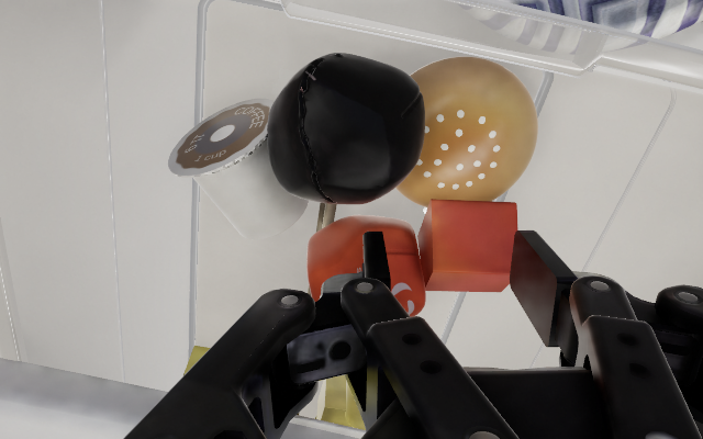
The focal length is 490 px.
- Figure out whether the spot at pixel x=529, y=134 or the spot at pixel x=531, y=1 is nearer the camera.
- That would be the spot at pixel x=531, y=1.
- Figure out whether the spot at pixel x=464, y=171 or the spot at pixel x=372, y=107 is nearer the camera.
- The spot at pixel x=372, y=107 is nearer the lens.
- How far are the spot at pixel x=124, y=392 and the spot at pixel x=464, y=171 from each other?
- roughly 14.9 cm
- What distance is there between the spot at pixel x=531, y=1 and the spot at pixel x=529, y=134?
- About 5.6 cm.
